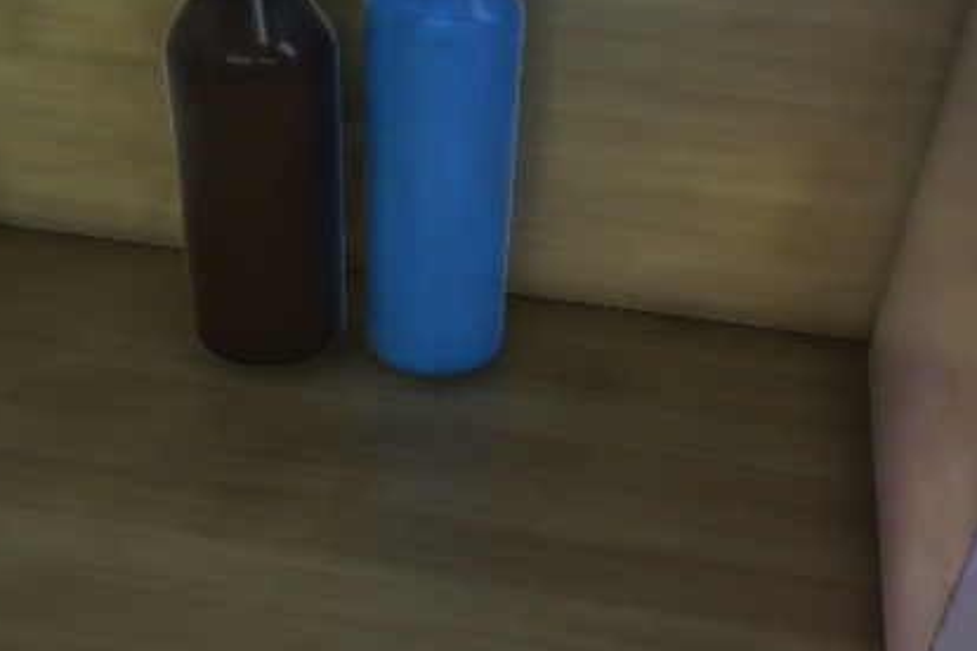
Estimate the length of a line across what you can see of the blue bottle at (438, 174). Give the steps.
Actual size ≈ 3.9 cm
Endpoints: (363, 174), (513, 174)
Apparent size = 513 - 363 = 150 px
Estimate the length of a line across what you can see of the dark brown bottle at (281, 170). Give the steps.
Actual size ≈ 4.2 cm
Endpoints: (177, 174), (341, 168)
Apparent size = √((341 - 177)² + (174 - 168)²) = 164 px
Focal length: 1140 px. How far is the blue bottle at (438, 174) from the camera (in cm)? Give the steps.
Distance = focal length × actual size / apparent size = 1140 × 3.9 / 150 = 29.6 cm
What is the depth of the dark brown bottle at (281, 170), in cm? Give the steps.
Distance = focal length × actual size / apparent size = 1140 × 4.2 / 164 = 29.2 cm
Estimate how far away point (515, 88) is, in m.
0.285
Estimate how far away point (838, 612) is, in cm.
25.5
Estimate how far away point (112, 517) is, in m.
0.268
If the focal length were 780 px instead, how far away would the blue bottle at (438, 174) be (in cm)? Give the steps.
Distance = focal length × actual size / apparent size = 780 × 3.9 / 150 = 20.3 cm
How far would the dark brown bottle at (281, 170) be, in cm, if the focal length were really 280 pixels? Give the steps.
Distance = focal length × actual size / apparent size = 280 × 4.2 / 164 = 7.2 cm
